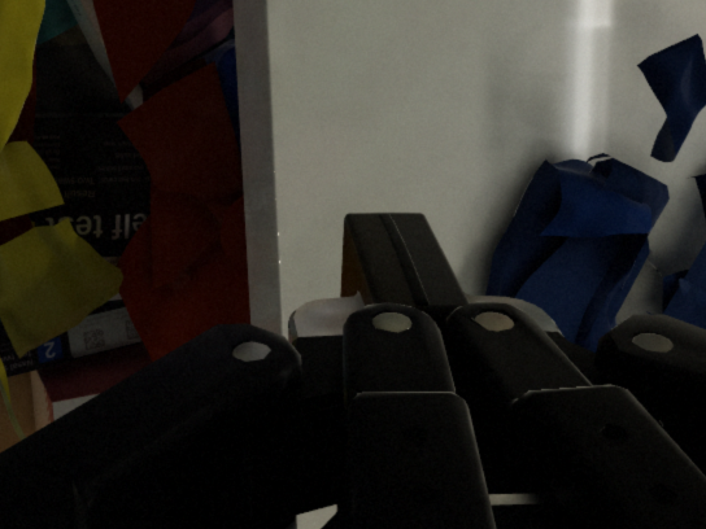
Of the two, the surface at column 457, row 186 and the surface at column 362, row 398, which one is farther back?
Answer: The surface at column 457, row 186
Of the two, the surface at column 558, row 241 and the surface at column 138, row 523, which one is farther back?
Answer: The surface at column 558, row 241
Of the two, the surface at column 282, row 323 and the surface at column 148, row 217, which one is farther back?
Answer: The surface at column 148, row 217
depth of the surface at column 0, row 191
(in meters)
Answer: 0.439 meters
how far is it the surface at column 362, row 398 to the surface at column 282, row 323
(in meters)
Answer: 0.355 meters
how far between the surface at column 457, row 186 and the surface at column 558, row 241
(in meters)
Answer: 0.057 meters
